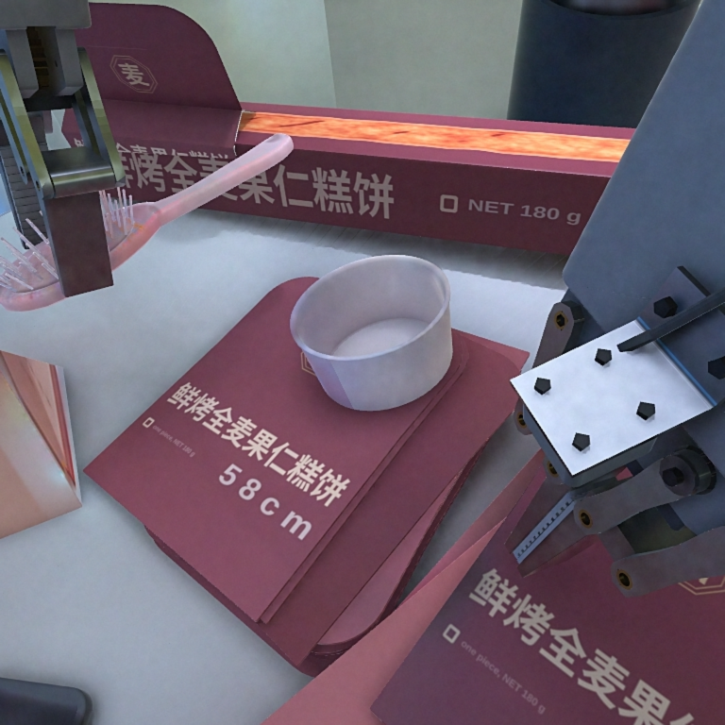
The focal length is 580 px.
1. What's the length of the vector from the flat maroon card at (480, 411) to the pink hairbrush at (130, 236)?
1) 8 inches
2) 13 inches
1)
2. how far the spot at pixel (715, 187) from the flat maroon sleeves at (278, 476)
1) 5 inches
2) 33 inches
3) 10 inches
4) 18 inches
3)
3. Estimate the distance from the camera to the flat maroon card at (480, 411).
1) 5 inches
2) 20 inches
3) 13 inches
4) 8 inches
3)
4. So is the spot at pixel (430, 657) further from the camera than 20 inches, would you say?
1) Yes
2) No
2)
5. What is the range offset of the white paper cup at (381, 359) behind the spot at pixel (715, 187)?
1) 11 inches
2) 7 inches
2)
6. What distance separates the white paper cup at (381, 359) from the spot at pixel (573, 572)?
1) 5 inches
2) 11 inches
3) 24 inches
1)
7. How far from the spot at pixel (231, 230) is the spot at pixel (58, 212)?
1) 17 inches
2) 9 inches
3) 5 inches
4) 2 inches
2)
